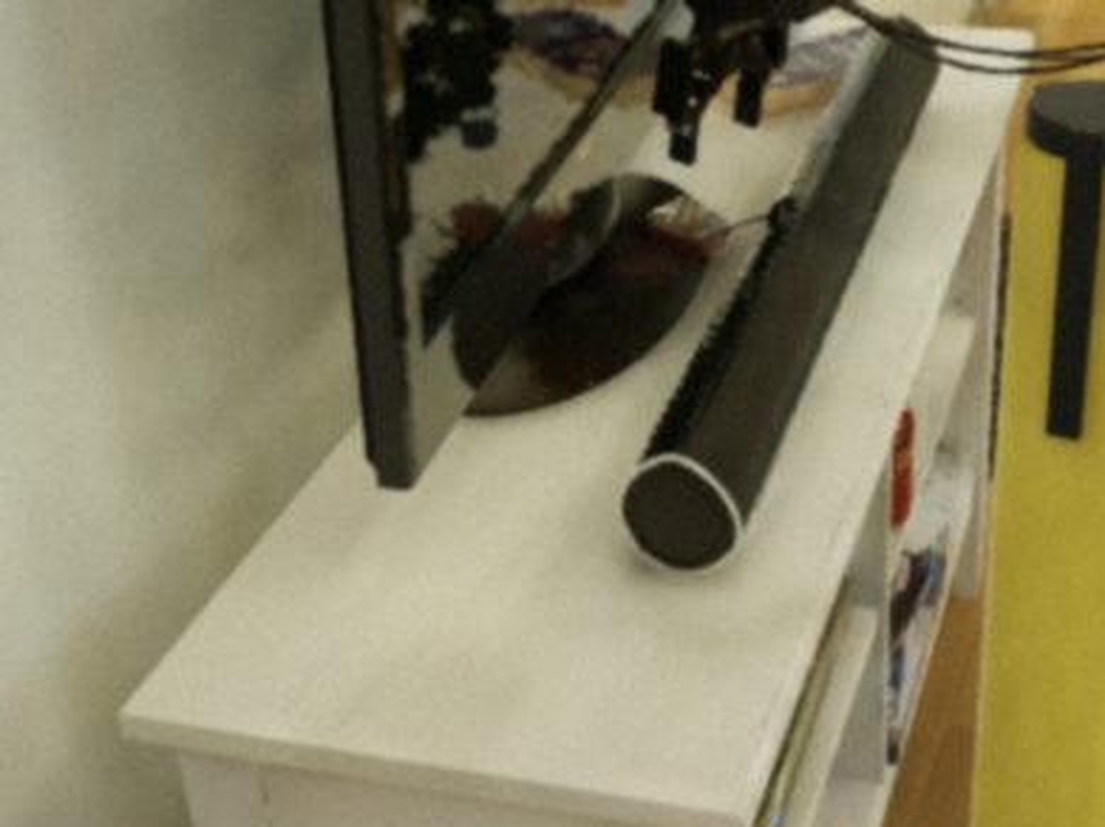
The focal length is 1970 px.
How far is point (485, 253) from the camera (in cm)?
128.8
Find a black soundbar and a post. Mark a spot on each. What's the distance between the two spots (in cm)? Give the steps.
Black soundbar: at (738, 414), depth ~ 121.1 cm
Post: at (1044, 505), depth ~ 80.2 cm
Offset in the image plane ~ 11.7 cm
Depth offset = 121.1 - 80.2 = 40.9 cm
Total distance = sqrt(offset in the image plane**2 + depth offset**2) = sqrt(11.7**2 + 40.9**2) = 42.5 cm
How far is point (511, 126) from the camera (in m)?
1.323
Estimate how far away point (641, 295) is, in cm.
150.0
